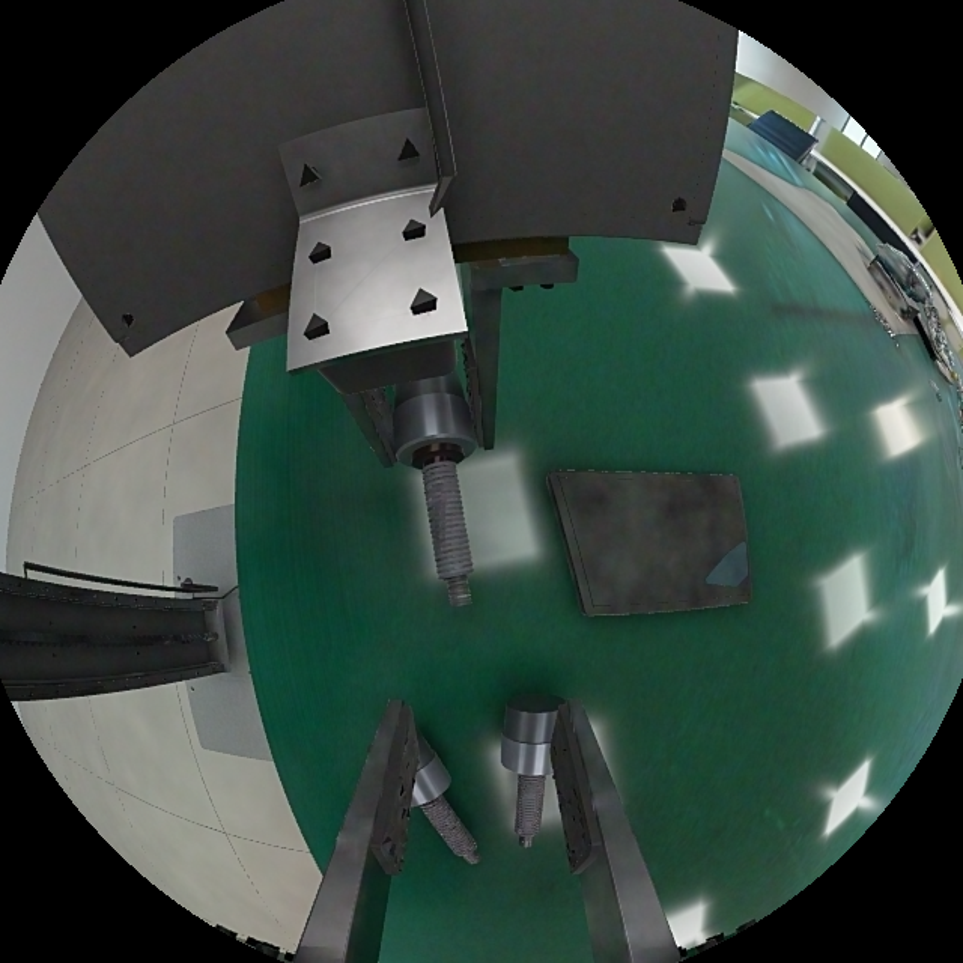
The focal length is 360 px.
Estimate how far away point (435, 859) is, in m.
0.126
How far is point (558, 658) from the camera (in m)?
0.167
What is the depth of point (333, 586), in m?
0.179
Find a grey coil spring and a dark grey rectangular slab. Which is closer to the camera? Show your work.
Grey coil spring: pixel (434, 476), depth ≈ 13.0 cm
Dark grey rectangular slab: pixel (680, 525), depth ≈ 17.6 cm
Compare the depths: 13.0 < 17.6
Answer: grey coil spring
